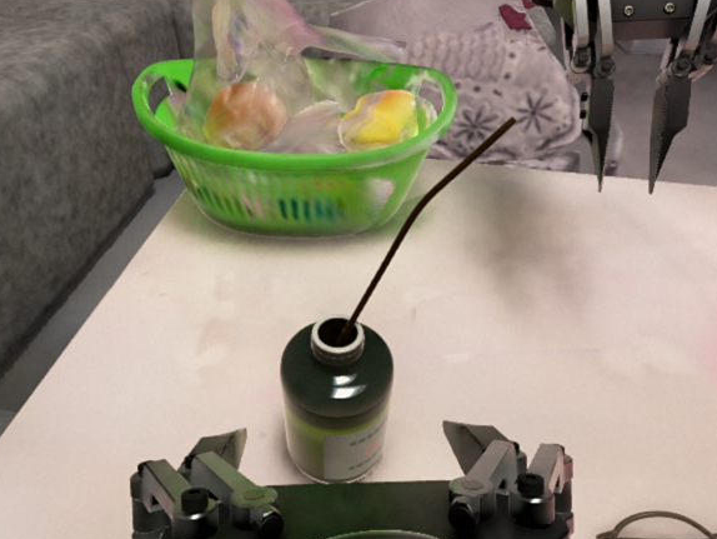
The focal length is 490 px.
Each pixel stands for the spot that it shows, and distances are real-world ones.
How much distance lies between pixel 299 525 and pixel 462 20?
1.176 m

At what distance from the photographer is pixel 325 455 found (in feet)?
0.836

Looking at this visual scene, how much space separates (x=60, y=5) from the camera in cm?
114.9

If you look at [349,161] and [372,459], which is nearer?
[372,459]

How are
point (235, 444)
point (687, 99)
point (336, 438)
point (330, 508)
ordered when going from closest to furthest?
point (330, 508) < point (235, 444) < point (336, 438) < point (687, 99)

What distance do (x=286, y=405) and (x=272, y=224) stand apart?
0.711ft

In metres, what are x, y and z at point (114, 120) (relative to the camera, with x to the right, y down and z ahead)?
(-0.547, -0.331, 1.098)

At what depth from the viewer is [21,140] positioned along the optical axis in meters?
0.841

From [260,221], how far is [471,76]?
0.766 m

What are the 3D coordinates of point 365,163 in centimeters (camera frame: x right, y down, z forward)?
(0.5, -8.0, 37.5)

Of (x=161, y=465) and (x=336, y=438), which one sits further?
(x=336, y=438)

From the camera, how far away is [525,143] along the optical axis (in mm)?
1090

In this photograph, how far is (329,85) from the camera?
1.701 feet

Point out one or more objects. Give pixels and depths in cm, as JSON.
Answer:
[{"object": "green plastic basket", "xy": [285, 181], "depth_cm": 39.3}, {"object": "clear plastic bag", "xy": [241, 26], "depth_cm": 30.8}, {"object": "green bottle", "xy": [346, 443], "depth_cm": 24.7}, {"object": "dark brown wire", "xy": [370, 292], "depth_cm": 22.9}]

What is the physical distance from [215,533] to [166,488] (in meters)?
0.019

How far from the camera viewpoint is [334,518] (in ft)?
0.376

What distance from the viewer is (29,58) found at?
892 millimetres

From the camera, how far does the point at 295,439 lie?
261 millimetres
